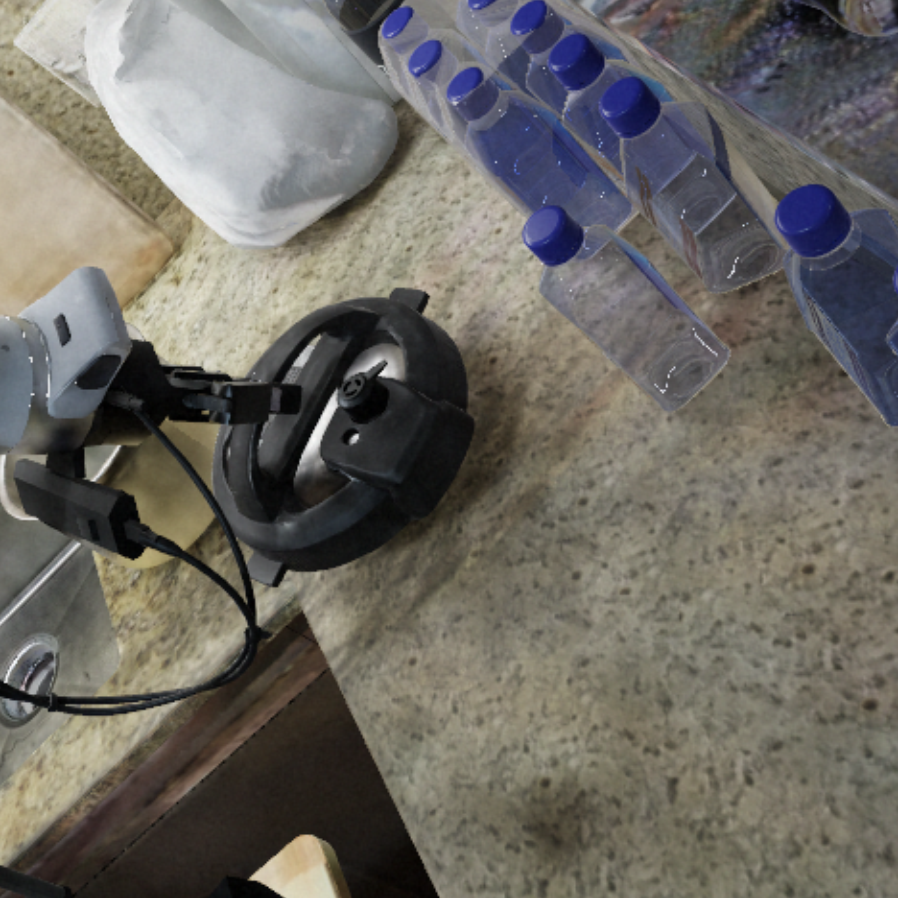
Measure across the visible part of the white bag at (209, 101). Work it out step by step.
Actual size: about 29.2 cm
Edge pixels: (89, 13), (345, 200)
Size in pixels = sqrt((345 - 89)^2 + (200 - 13)^2) = 317 px
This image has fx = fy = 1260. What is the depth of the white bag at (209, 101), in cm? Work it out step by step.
Distance = focal length * actual size / size in pixels = 1260 * 29.2 / 317 = 116.1 cm
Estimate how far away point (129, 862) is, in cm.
119.0
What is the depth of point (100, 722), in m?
1.111
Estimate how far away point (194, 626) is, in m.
1.086
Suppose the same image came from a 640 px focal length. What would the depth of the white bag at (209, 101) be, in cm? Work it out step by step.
Distance = focal length * actual size / size in pixels = 640 * 29.2 / 317 = 59.0 cm
